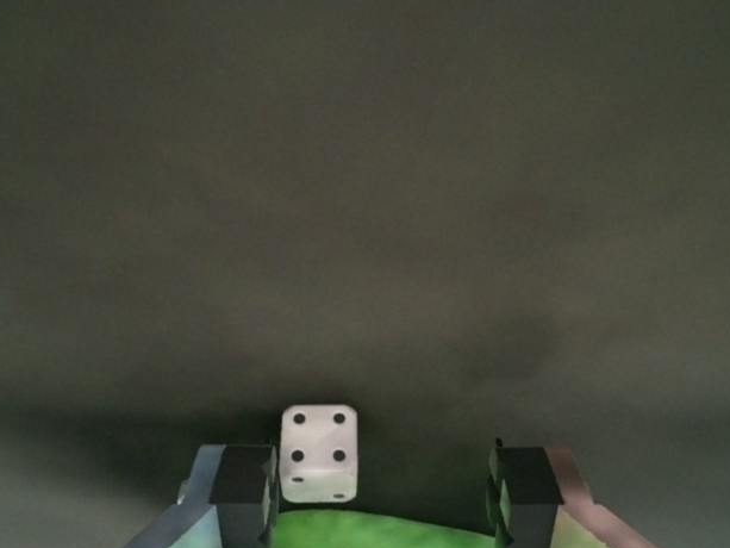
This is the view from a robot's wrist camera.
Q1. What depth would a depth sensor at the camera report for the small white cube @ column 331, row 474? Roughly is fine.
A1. In camera coordinates, the small white cube @ column 331, row 474 has a depth of 0.12 m.

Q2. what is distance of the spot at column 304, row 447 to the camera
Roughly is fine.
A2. The camera is separated from the spot at column 304, row 447 by 0.13 m.

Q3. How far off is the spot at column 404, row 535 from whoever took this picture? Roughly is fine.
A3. From the lens, the spot at column 404, row 535 is about 0.18 m away.

